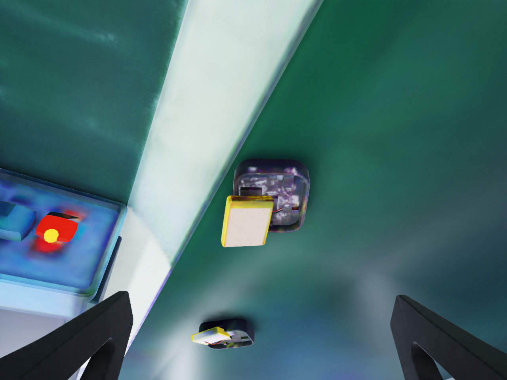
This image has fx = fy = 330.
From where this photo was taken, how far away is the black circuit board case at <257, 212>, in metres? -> About 0.184 m.
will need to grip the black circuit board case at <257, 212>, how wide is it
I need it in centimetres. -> About 4.7 cm.
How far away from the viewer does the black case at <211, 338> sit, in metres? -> About 0.303 m.
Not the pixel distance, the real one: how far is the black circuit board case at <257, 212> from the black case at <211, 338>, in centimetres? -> About 17.8 cm.
